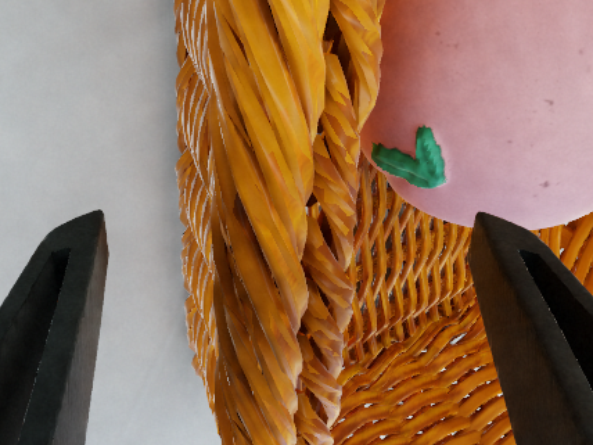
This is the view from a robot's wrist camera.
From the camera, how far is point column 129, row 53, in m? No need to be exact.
Around 0.17m.

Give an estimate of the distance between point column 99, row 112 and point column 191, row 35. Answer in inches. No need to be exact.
Around 1in.

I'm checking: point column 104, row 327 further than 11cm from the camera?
Yep.

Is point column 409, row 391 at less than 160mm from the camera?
Nope.

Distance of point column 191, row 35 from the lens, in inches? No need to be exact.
Around 6in.

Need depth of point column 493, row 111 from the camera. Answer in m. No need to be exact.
Around 0.15m.

